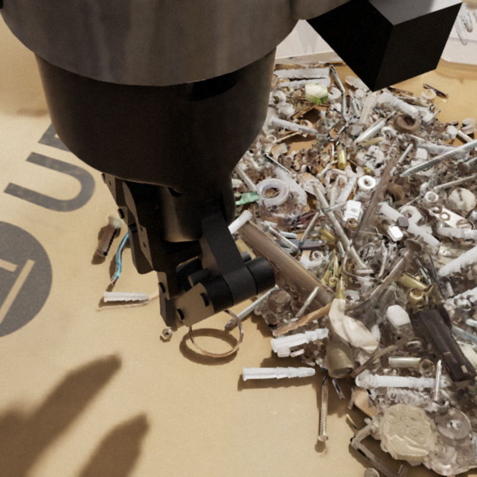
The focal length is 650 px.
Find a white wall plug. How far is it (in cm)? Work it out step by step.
Pixel: (263, 371)
Endpoints: (243, 373), (314, 373)
Size in pixels = 314 - 243 = 71 px
True size ≈ 3.9 cm
Distance from the camera = focal length * true size / size in pixels = 650 * 3.9 / 71 = 35.7 cm
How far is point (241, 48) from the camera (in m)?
0.162
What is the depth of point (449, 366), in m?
0.334
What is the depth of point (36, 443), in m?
0.324
